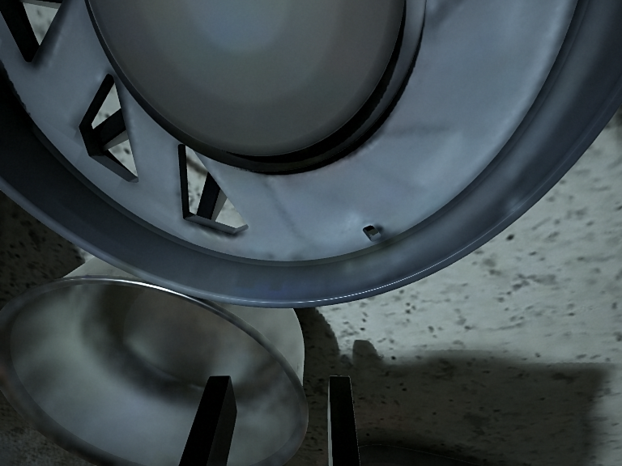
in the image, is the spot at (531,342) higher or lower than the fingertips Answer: The spot at (531,342) is higher in the image.
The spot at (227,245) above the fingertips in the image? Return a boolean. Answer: True.
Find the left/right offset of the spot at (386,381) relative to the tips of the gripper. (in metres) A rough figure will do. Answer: Best guess: 0.05 meters right.
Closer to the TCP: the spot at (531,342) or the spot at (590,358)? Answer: Closer one's the spot at (531,342).
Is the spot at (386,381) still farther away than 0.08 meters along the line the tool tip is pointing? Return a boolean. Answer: False
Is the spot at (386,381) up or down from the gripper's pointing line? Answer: Go down.
